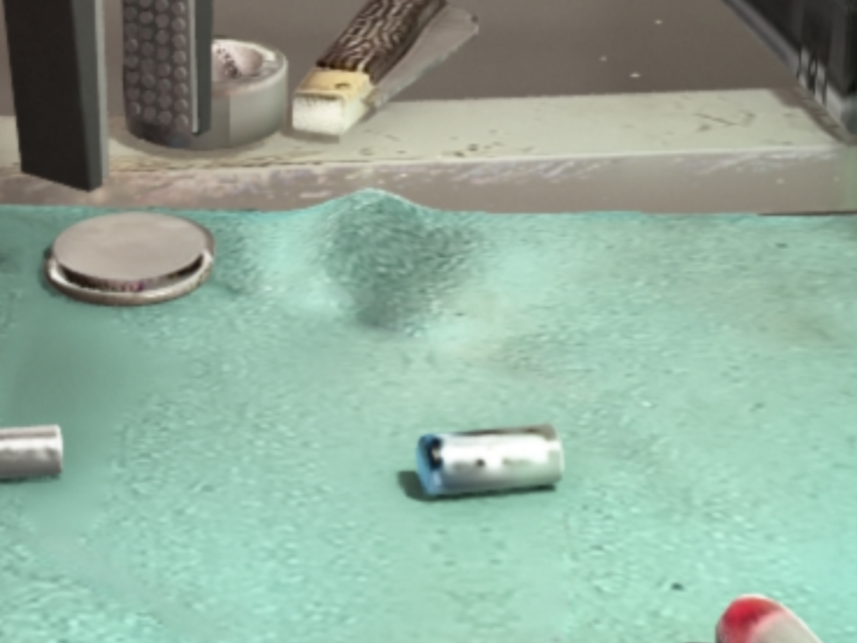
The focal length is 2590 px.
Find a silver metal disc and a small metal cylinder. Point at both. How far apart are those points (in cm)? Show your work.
Silver metal disc: at (166, 258), depth ≈ 61.0 cm
Small metal cylinder: at (495, 456), depth ≈ 50.5 cm
Gap in the image plane ≈ 6.7 cm
Depth gap = 61.0 - 50.5 = 10.5 cm
Total distance = √(gap in the image plane² + depth gap²) = √(6.7² + 10.5²) = 12.5 cm
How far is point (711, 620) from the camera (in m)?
0.465
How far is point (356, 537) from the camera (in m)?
0.497
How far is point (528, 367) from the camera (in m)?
0.559
